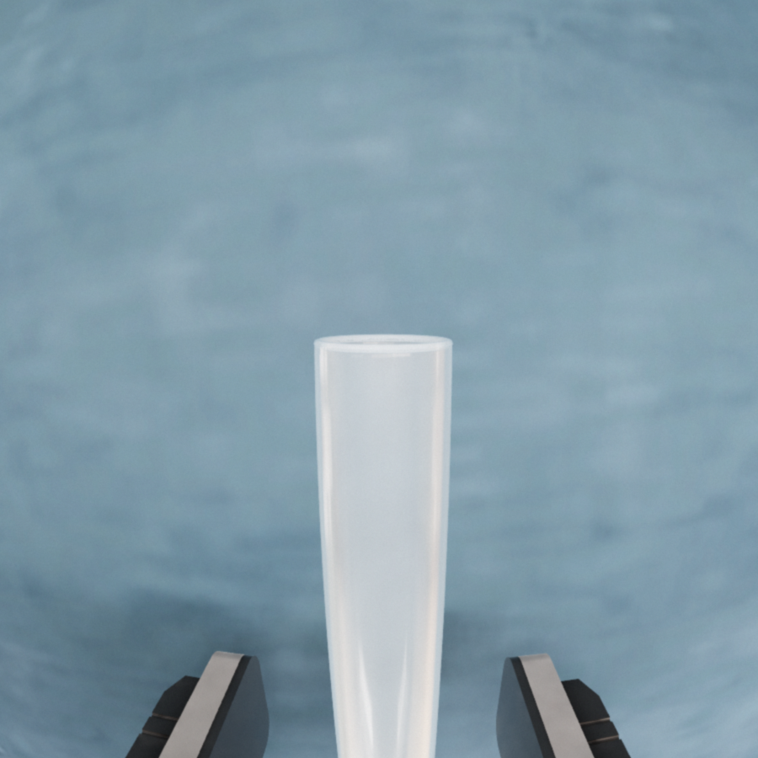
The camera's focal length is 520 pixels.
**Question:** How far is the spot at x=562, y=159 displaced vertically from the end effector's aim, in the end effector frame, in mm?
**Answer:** 94 millimeters up

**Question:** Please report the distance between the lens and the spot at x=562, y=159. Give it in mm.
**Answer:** 86 millimeters

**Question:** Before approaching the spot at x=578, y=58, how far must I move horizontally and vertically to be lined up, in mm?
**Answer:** 38 millimeters right; 116 millimeters up

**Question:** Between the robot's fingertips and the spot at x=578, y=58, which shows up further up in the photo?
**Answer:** the spot at x=578, y=58

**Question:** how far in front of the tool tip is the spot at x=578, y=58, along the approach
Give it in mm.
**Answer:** 25 millimeters

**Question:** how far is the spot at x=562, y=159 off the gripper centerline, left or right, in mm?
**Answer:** 33 millimeters right

